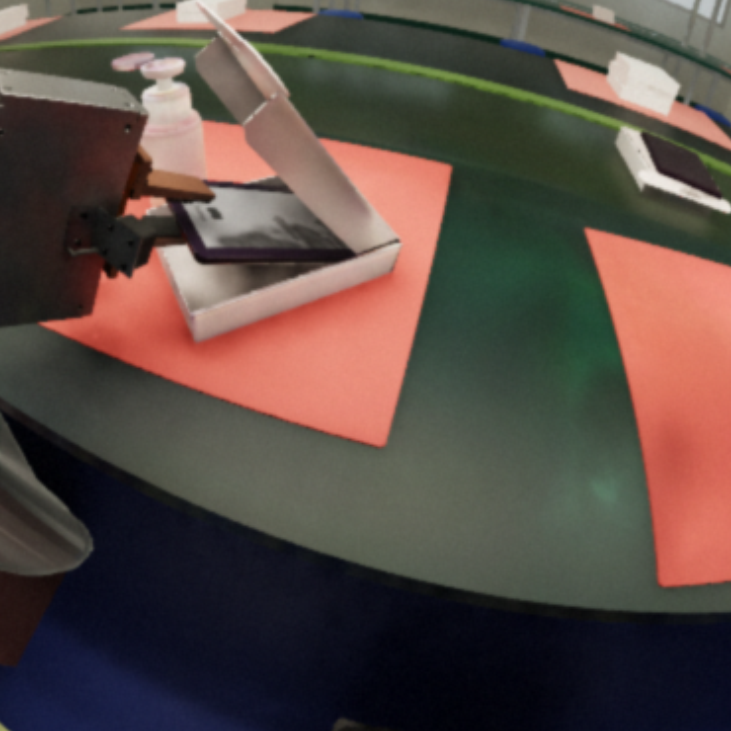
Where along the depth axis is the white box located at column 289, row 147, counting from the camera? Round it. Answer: The depth at the white box located at column 289, row 147 is 9in.
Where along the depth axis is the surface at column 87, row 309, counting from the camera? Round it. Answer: The depth at the surface at column 87, row 309 is 10in.
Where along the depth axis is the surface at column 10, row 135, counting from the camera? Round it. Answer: The depth at the surface at column 10, row 135 is 6in.
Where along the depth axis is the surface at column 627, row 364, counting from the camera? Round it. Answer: The depth at the surface at column 627, row 364 is 13in.
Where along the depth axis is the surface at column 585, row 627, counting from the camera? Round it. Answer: The depth at the surface at column 585, row 627 is 34in.
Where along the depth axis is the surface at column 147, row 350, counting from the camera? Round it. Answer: The depth at the surface at column 147, row 350 is 12in.
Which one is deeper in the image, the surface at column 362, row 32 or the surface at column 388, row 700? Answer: For the surface at column 388, row 700 versus the surface at column 362, row 32, the deeper object is the surface at column 362, row 32.
